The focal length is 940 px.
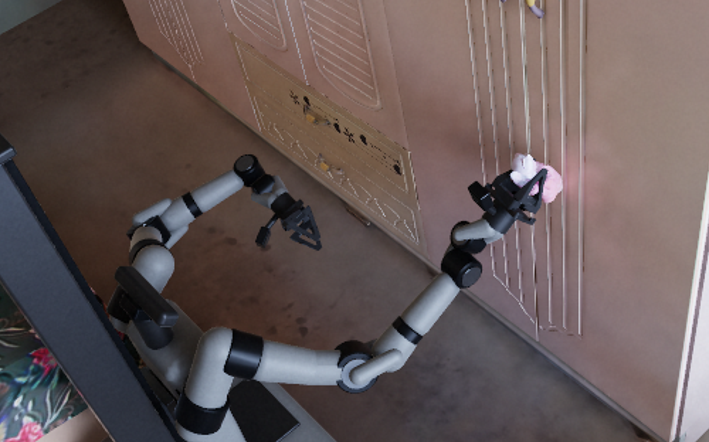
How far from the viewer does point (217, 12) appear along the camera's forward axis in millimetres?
2755

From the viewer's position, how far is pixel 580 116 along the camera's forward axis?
1.67 meters

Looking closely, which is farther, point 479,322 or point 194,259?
point 194,259

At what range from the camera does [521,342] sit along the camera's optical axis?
2.47 metres

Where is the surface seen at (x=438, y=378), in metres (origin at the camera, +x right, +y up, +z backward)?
(0.219, -0.411, -2.440)

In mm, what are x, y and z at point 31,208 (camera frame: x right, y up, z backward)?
(-506, 19, -1484)

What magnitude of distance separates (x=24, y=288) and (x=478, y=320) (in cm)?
133.9

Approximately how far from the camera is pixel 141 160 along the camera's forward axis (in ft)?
10.61

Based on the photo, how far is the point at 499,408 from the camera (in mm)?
2351

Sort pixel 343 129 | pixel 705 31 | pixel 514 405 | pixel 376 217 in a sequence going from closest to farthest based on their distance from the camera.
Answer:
1. pixel 705 31
2. pixel 514 405
3. pixel 343 129
4. pixel 376 217

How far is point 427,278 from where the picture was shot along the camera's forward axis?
267.3 centimetres

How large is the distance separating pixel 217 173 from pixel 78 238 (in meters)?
0.49

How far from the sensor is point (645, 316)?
1865 mm

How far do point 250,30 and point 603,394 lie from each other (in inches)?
53.49

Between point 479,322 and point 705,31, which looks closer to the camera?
point 705,31

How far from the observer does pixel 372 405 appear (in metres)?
2.42

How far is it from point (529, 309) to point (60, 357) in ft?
3.66

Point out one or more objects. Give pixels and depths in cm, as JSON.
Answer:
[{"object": "pinkish wardrobe door", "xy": [338, 4], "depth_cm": 213.4}, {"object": "tan drawer", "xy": [372, 142], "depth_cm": 241.7}]
